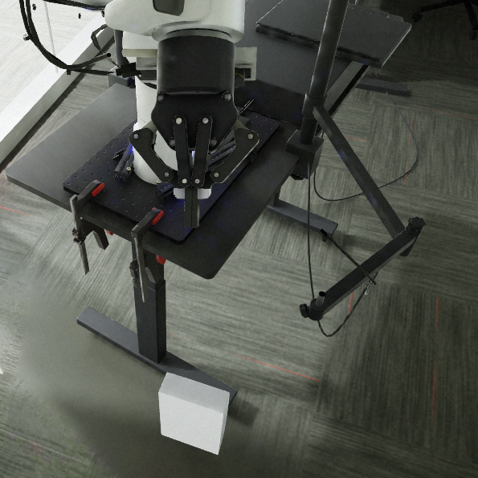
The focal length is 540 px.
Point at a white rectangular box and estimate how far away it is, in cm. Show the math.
Pixel: (189, 417)
Edge pixels: (159, 402), (225, 424)
Apparent span = √((225 - 159)² + (424 - 402)²) = 70 px
Physical span ≈ 8.1 cm
Depth = focal length × physical span / apparent span = 540 × 8.1 / 70 = 62.5 cm
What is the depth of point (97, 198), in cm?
112.3
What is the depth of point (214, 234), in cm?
107.0
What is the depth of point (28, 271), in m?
2.145
